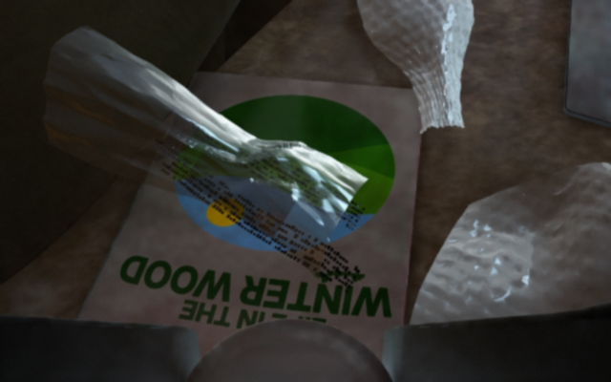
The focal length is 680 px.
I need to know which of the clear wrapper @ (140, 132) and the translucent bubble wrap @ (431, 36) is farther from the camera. The translucent bubble wrap
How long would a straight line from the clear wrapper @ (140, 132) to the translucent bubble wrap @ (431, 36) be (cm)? 20 cm
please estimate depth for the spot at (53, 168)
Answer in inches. 13 in
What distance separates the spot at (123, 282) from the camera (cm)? 34 cm
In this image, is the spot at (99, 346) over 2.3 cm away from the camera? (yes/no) Yes
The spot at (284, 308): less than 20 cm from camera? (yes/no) No
